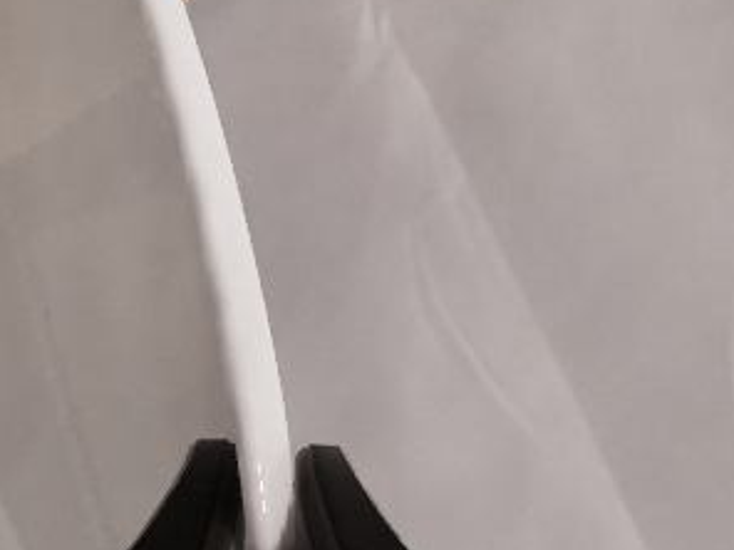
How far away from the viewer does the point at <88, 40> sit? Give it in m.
Approximately 0.154 m.

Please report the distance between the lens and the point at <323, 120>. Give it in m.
Somewhere near 0.489 m.

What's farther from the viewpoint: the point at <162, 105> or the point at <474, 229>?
Looks like the point at <474, 229>.

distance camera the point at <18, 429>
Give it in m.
The point at <18, 429> sits about 0.216 m away.

